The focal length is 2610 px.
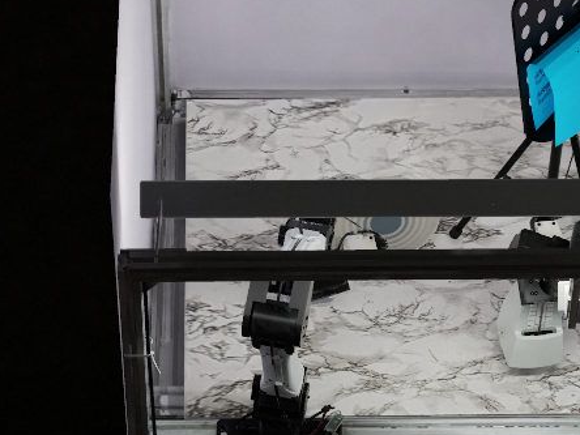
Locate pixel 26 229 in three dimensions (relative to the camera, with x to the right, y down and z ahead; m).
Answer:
(-0.554, 0.025, 5.482)

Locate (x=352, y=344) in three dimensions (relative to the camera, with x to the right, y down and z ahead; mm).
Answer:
(103, 211, 4335)

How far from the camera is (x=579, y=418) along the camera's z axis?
4242 millimetres

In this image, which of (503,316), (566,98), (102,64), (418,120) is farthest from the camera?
(102,64)

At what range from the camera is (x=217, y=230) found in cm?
449.2

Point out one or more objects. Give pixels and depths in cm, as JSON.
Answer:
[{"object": "blue sheet music paper", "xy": [579, 80], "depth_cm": 399.5}, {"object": "black music stand", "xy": [575, 12], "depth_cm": 410.8}]

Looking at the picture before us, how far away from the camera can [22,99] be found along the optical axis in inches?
225.24

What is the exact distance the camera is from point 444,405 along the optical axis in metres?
4.25

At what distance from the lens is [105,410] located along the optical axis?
5180mm

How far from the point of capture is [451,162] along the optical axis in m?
4.60

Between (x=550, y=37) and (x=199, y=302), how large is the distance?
0.80m

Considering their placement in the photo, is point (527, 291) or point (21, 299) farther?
point (21, 299)

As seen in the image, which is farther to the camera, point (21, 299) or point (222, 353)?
point (21, 299)

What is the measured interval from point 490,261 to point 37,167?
7.599ft

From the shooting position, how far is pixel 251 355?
431.8 cm

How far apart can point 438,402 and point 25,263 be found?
4.671ft

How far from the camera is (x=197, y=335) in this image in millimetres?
4345

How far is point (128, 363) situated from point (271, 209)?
0.32 metres
